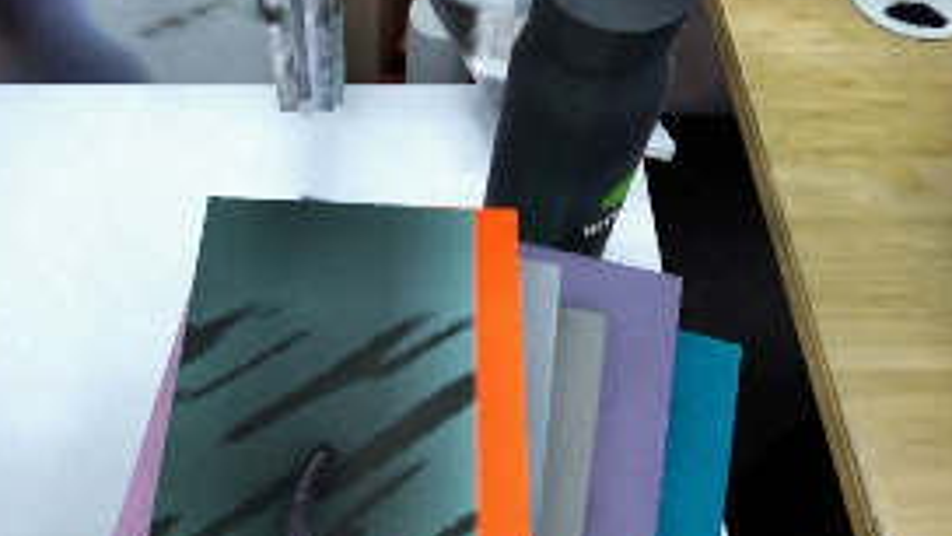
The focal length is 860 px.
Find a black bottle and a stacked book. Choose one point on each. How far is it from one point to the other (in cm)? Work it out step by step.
Black bottle: pixel (593, 127), depth ≈ 39.7 cm
Stacked book: pixel (320, 292), depth ≈ 36.7 cm
Gap across the image ≈ 14.5 cm
Depth gap = 39.7 - 36.7 = 3.0 cm
Straight-line distance = √(gap across the image² + depth gap²) = √(14.5² + 3.0²) = 14.8 cm
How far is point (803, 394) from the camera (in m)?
1.299
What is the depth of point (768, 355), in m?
1.330
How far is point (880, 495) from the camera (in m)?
0.441
